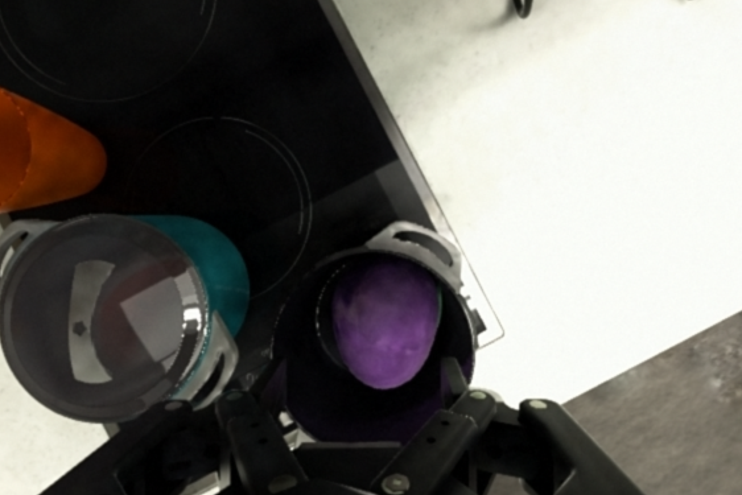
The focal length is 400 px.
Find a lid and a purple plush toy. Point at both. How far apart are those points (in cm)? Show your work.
Lid: at (75, 317), depth ~ 19.7 cm
Purple plush toy: at (371, 306), depth ~ 23.8 cm
Difference in the image plane ~ 14.5 cm
Depth difference = 23.8 - 19.7 = 4.1 cm
Total distance = sqrt(difference in the image plane**2 + depth difference**2) = sqrt(14.5**2 + 4.1**2) = 15.1 cm
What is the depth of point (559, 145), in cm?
30.5
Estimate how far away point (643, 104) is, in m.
0.30
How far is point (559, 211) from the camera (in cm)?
30.4
